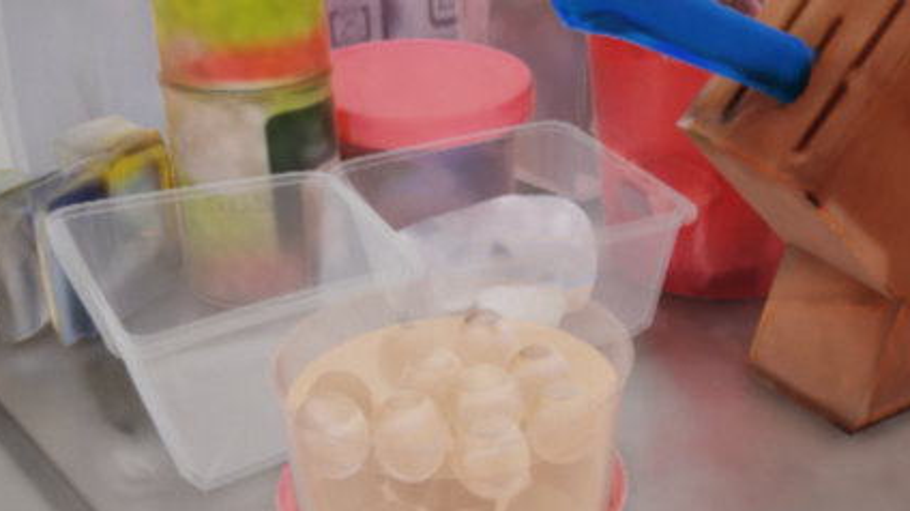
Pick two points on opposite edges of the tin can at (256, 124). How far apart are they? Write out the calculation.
Actual size ≈ 8.1 cm
Edge pixels: (167, 130), (336, 119)
Size in pixels = √((336 - 167)² + (130 - 119)²) = 169 px
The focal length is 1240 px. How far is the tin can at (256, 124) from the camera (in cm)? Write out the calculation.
Distance from the camera = focal length × actual size / size in pixels = 1240 × 8.1 / 169 = 59.4 cm
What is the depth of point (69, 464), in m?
0.518
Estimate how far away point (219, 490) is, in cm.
50.3
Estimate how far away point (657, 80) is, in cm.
59.1
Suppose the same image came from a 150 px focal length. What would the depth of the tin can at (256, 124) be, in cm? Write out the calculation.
Distance from the camera = focal length × actual size / size in pixels = 150 × 8.1 / 169 = 7.2 cm
